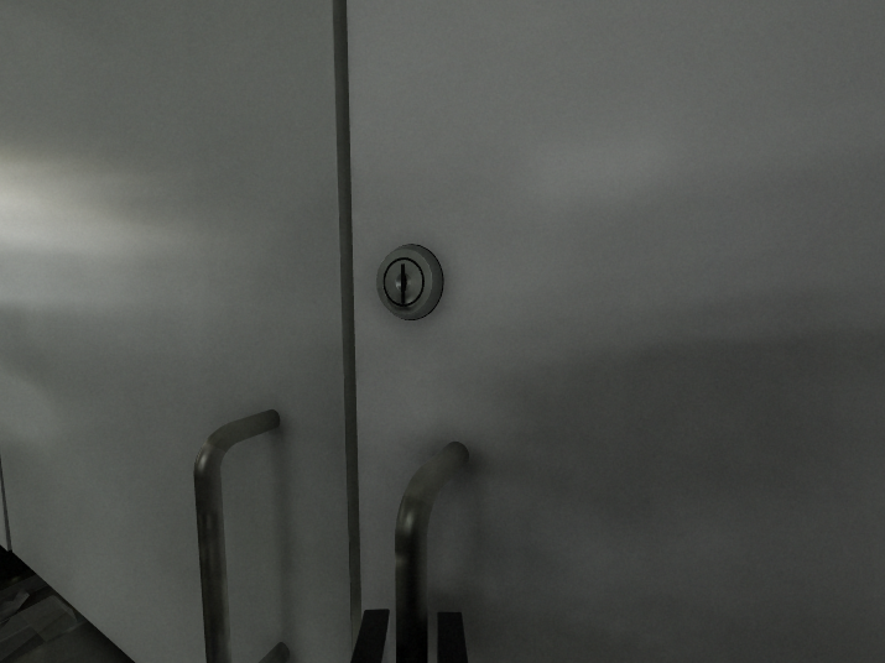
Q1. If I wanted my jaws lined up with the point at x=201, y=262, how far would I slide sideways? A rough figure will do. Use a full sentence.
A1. Laterally, the point at x=201, y=262 lies away from the gripper tips by 4 in left.

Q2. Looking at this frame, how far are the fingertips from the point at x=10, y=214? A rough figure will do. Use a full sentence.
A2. Right now, the point at x=10, y=214 is 15 in from the gripper tips.

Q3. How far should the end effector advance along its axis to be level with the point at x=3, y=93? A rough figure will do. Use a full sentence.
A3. Along the gripper's pointing direction, the point at x=3, y=93 lies ahead of the fingertips by 4 in.

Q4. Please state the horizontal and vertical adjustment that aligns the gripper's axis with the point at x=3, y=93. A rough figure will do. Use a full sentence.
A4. The in-plane displacement between the gripper axis and the point at x=3, y=93 amounts to 11 in left and 10 in up.

